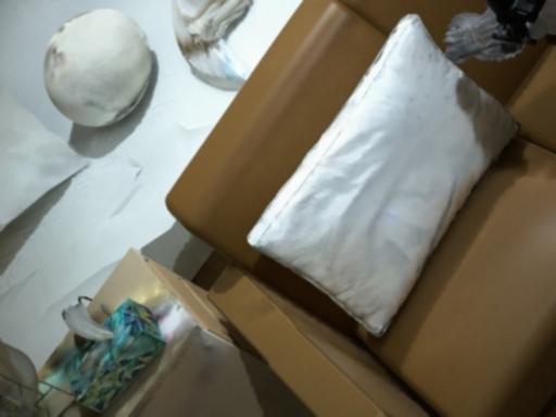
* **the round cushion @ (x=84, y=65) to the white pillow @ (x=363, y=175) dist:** 3 ft
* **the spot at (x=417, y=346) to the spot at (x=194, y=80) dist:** 3 ft
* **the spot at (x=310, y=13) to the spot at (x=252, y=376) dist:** 3 ft
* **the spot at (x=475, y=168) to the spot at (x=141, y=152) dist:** 3 ft
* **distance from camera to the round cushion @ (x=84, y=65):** 10 ft
